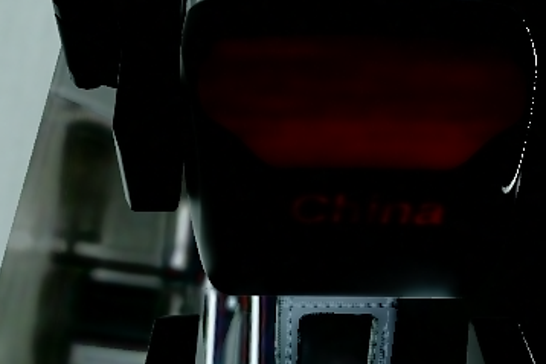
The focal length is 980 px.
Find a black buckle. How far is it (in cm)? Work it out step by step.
Position in the image: (282, 125)
Endpoints: (189, 204), (515, 204)
Size in pixels = 515 - 189 = 326 px
Physical size ~ 4.6 cm
Distance = focal length * physical size / size in pixels = 980 * 4.6 / 326 = 13.8 cm
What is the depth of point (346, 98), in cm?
13.2
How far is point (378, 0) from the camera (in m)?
0.146
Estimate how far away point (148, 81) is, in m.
0.142
